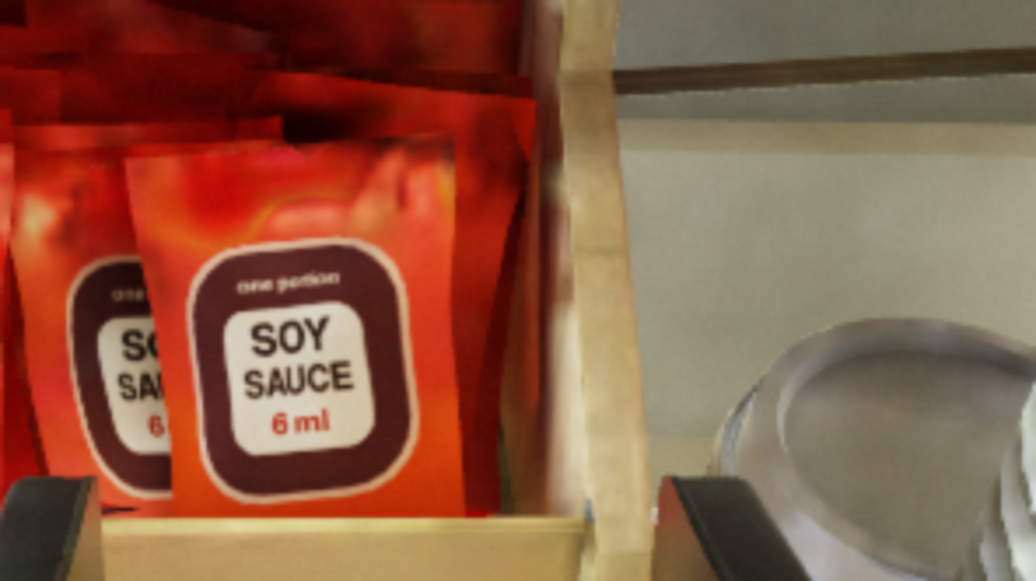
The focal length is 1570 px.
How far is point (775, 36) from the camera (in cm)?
39.2
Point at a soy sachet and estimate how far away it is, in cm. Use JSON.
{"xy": [348, 358], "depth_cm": 21.1}
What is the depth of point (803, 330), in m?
0.439
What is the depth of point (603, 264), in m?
0.207
